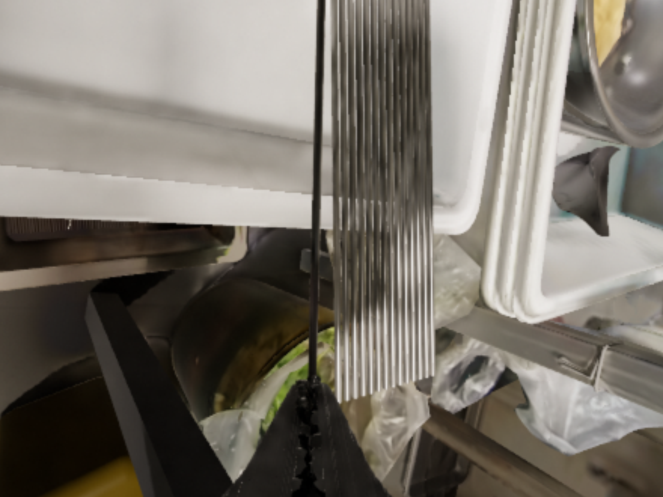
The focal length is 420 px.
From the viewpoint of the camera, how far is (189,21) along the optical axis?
15.5cm

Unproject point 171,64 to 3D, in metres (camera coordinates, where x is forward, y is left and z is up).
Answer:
(0.154, 0.062, 0.071)

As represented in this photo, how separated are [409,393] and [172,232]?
16.81 inches

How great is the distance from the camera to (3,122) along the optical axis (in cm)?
10.5

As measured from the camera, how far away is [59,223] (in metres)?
0.531

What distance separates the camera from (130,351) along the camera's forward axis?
0.469m

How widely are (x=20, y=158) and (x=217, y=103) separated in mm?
89

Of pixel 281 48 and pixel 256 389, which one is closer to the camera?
pixel 281 48

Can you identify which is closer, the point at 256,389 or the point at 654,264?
the point at 654,264

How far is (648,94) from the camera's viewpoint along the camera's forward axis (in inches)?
11.52

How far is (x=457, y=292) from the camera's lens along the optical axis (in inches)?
21.73

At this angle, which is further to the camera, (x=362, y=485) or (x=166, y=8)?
(x=166, y=8)

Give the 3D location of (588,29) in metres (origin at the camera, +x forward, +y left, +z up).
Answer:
(0.199, -0.119, 0.102)

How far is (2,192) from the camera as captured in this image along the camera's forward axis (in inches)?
3.44

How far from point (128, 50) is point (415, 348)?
0.153 m

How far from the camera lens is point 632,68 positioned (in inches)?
11.85

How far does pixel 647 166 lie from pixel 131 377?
1.649ft

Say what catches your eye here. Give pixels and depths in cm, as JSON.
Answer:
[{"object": "metal skewer", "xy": [360, 152], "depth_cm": 14.5}, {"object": "loose skewer", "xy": [317, 95], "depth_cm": 9.1}]
